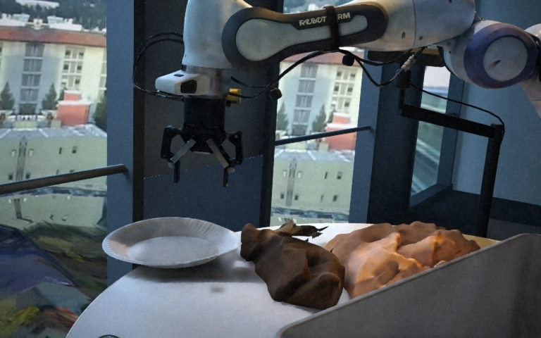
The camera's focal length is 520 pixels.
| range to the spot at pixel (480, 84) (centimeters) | 84.8 |
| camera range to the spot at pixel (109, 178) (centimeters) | 219.9 |
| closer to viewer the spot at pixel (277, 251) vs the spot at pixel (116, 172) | spot at pixel (277, 251) |
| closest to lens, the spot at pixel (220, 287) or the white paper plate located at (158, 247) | spot at pixel (220, 287) |
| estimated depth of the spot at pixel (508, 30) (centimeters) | 80.3 |
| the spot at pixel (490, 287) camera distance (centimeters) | 50.7 |
